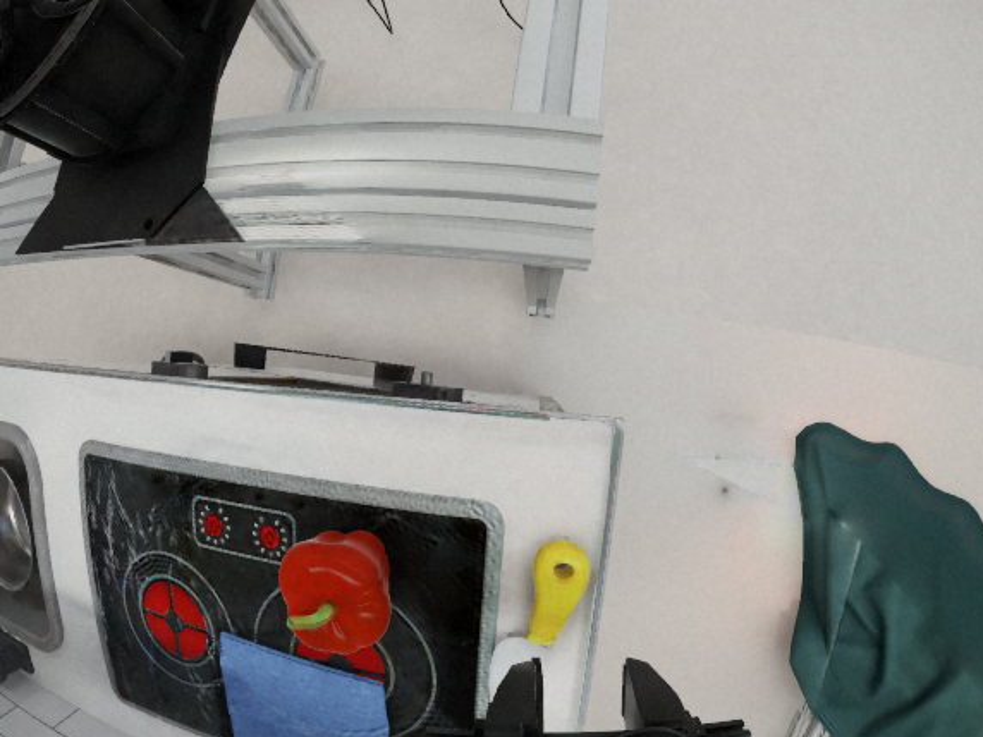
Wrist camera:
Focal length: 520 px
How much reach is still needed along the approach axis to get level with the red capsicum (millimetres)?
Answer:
10 mm
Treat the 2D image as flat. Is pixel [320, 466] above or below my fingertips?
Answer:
Above
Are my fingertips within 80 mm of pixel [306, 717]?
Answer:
No
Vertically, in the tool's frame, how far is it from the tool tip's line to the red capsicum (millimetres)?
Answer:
Up 24 mm
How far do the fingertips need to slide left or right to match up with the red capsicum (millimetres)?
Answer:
Left 93 mm
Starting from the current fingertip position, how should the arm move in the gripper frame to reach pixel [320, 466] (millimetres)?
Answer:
Left 124 mm, up 76 mm, forward 64 mm
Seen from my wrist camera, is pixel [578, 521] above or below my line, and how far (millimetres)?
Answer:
Up 51 mm
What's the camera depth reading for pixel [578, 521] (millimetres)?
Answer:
243 mm
